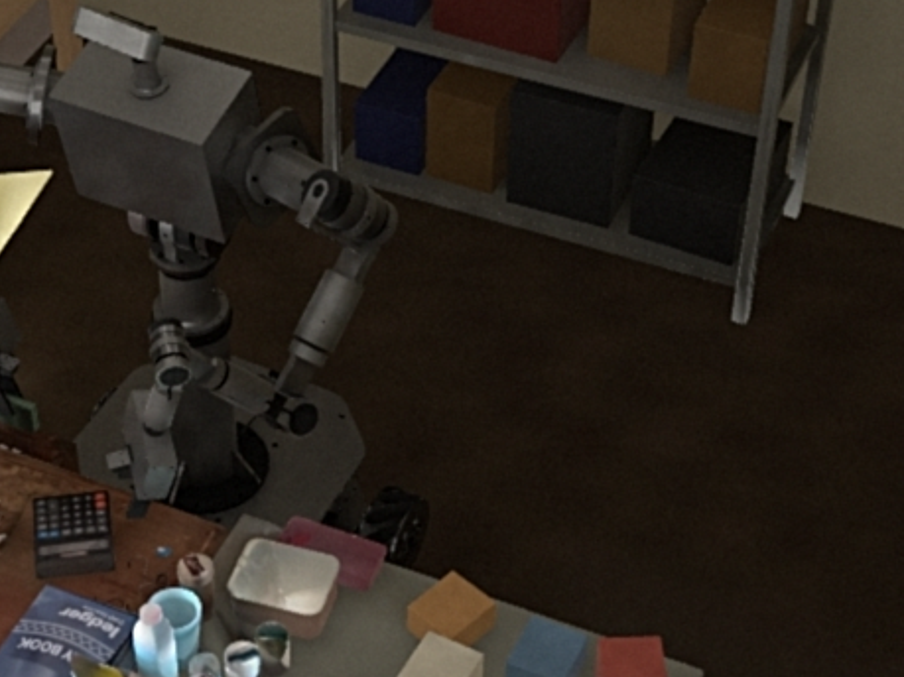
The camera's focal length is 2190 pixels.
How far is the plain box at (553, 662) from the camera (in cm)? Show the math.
Actual size ≈ 10.3 cm
Edges: (514, 648), (578, 672)
Apparent size = √((578 − 514)² + (672 − 648)²) = 68 px
Depth = focal length × actual size ÷ apparent size = 2190 × 10.3 ÷ 68 = 331.7 cm
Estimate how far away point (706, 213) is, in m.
4.783
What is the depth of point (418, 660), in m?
3.158
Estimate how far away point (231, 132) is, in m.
3.485
